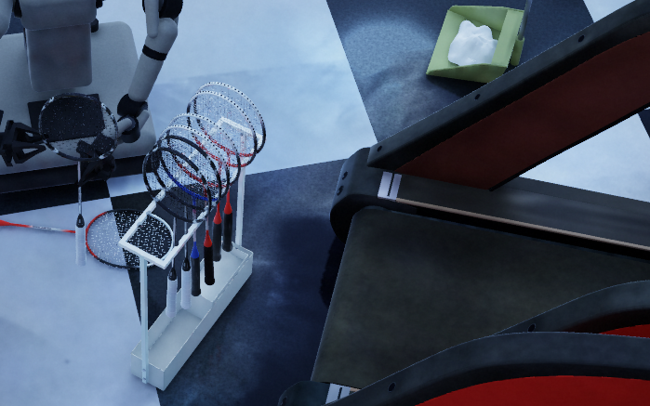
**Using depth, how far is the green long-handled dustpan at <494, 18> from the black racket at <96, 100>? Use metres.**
1.70

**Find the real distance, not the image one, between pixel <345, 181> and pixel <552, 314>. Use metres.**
1.18

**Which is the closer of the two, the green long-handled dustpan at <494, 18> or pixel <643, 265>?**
pixel <643, 265>

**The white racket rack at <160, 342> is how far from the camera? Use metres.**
4.72

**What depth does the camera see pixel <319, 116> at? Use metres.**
5.24

